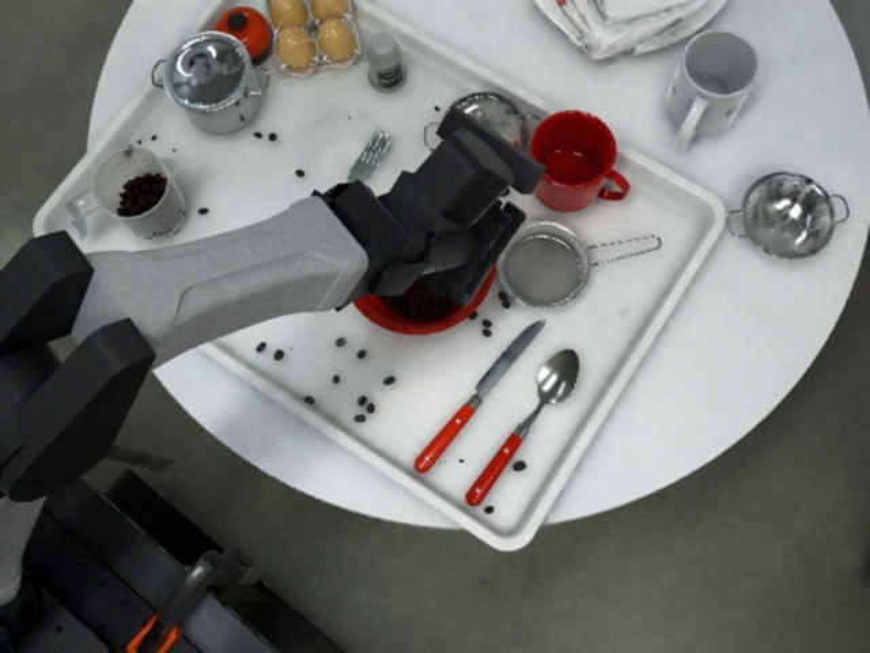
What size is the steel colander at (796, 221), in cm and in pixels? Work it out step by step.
Real size ≈ 10.0 cm
Edge pixels: (746, 192), (830, 240)
Size in pixels = √((830 - 746)² + (240 - 192)²) = 97 px
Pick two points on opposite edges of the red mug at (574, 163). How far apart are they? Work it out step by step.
Real size ≈ 10.7 cm
Edge pixels: (561, 111), (586, 206)
Size in pixels = √((586 - 561)² + (206 - 111)²) = 98 px
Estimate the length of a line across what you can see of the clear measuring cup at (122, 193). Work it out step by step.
Real size ≈ 10.4 cm
Edge pixels: (78, 194), (180, 192)
Size in pixels = √((180 - 78)² + (194 - 192)²) = 102 px
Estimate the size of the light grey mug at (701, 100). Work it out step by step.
Real size ≈ 13.3 cm
Edge pixels: (678, 148), (736, 32)
Size in pixels = √((736 - 678)² + (148 - 32)²) = 130 px
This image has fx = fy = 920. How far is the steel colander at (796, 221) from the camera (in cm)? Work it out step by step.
Distance = focal length · real size / size in pixels = 920 · 10.0 / 97 = 94.8 cm
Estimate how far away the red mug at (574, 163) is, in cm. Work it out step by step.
Distance = focal length · real size / size in pixels = 920 · 10.7 / 98 = 100.4 cm
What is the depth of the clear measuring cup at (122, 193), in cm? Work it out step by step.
Distance = focal length · real size / size in pixels = 920 · 10.4 / 102 = 93.8 cm
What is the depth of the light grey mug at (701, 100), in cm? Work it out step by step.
Distance = focal length · real size / size in pixels = 920 · 13.3 / 130 = 94.1 cm
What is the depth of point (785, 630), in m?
1.589
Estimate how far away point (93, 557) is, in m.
0.811
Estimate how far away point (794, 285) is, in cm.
100.8
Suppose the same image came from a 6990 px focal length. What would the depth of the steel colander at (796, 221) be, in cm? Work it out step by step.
Distance = focal length · real size / size in pixels = 6990 · 10.0 / 97 = 720.6 cm
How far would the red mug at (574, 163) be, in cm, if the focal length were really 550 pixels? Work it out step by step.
Distance = focal length · real size / size in pixels = 550 · 10.7 / 98 = 60.1 cm
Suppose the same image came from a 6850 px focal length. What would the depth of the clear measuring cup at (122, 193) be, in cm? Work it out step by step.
Distance = focal length · real size / size in pixels = 6850 · 10.4 / 102 = 698.4 cm
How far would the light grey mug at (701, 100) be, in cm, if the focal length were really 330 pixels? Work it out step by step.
Distance = focal length · real size / size in pixels = 330 · 13.3 / 130 = 33.8 cm
